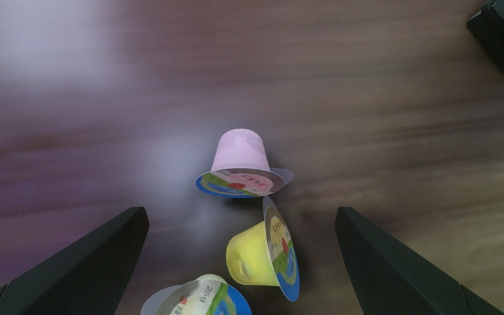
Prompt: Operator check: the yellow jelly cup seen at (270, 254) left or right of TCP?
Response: Right

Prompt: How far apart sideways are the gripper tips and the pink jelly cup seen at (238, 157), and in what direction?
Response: 3mm left

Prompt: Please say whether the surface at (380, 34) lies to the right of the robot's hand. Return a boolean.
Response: True

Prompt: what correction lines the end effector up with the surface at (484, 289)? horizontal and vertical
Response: 175mm right, then 101mm down

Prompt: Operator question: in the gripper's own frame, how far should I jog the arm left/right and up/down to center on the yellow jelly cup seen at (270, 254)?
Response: 12mm right, then 28mm down

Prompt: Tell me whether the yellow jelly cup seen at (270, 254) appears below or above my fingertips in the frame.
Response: Below

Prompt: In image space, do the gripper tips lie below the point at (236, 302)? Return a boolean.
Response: False

